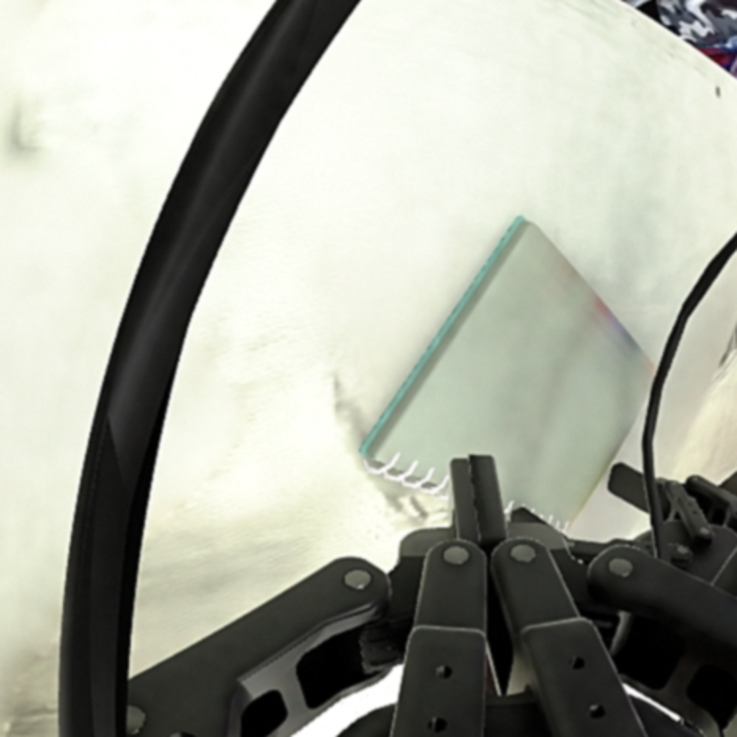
how much distance between gripper fingers and the spiral notebook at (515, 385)
(Unit: inches) Answer in JSON.
Answer: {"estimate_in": 4.3}
Is my hand nearer to the point at (449, 350) or to the point at (534, 246)? Answer in JSON.
Answer: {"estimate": "point at (449, 350)"}
How deep is the point at (449, 358) relative to the fingertips, in the gripper's pointing direction in inches? Answer in JSON.
Answer: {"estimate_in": 3.2}
For the point at (449, 358), what's the left/right correction for the gripper in inches? Answer in JSON. Count left as positive.
Answer: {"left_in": 0.1}
